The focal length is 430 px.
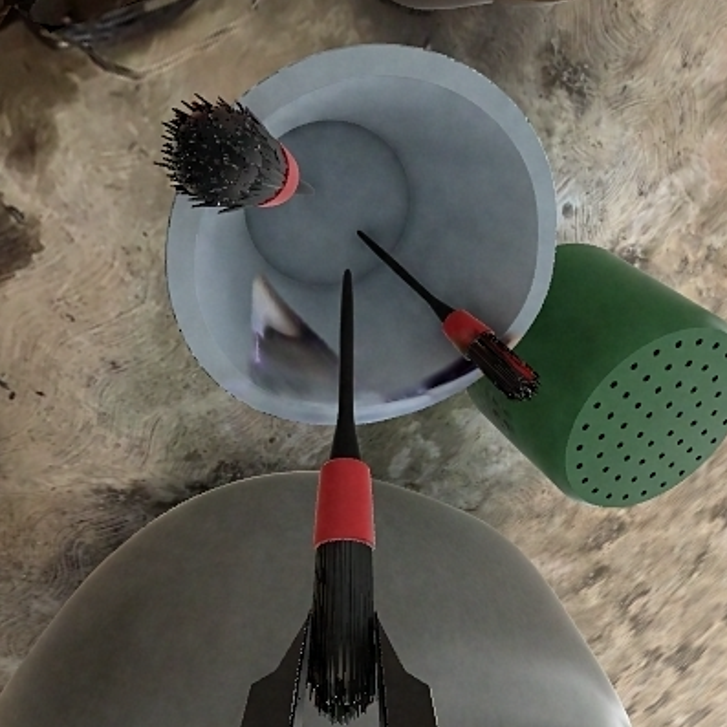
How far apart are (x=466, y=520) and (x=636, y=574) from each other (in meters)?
0.54

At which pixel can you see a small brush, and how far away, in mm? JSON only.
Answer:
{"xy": [502, 361], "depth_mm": 258}

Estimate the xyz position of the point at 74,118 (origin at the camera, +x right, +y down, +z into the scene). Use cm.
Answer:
(-20.9, -18.4, 25.6)

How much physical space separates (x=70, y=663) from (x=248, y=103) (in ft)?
1.26

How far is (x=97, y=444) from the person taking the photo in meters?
0.42

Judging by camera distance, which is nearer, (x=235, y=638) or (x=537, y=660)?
(x=235, y=638)

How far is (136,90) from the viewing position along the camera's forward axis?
10.03 inches

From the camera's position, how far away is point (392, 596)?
1.175 ft

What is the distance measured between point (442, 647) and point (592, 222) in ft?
1.28

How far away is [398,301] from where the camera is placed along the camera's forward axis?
1.128 feet

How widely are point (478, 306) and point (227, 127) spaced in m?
0.22

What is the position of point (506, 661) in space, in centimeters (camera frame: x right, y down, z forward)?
(9.8, 18.6, 38.1)

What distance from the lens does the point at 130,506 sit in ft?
1.56

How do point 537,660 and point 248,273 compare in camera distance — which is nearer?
point 248,273

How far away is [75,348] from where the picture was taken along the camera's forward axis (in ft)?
1.18

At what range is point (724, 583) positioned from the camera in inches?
38.97

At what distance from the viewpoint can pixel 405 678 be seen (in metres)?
0.13
